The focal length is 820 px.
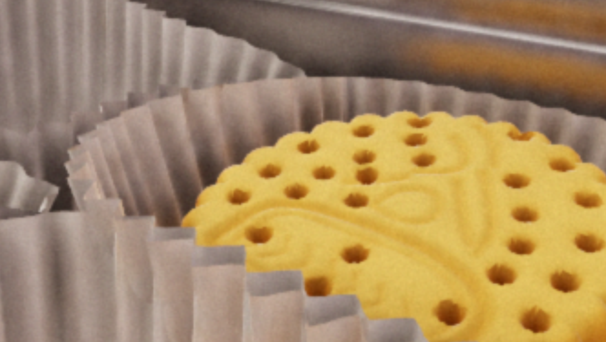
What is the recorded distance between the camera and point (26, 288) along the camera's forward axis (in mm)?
73

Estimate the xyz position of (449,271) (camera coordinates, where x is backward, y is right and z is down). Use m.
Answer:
(-0.077, 0.014, 0.009)

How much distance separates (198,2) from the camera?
0.427 feet

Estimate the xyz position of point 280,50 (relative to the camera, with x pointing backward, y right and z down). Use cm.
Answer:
(-12.5, -0.3, -1.9)

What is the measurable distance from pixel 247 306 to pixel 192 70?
2.81 inches

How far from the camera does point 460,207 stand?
8.5 centimetres

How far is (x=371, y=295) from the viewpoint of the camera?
0.245 ft

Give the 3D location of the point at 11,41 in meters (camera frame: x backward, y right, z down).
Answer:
(-0.140, -0.049, -0.022)

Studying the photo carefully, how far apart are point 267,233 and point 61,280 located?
0.02 m

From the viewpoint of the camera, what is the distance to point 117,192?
9.2 centimetres

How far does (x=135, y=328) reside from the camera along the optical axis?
0.07 metres

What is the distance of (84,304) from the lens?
75mm

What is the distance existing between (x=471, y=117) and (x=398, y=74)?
1.9cm

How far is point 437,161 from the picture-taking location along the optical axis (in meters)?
0.09

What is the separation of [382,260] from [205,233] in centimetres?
1.9

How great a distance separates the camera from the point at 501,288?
0.07m
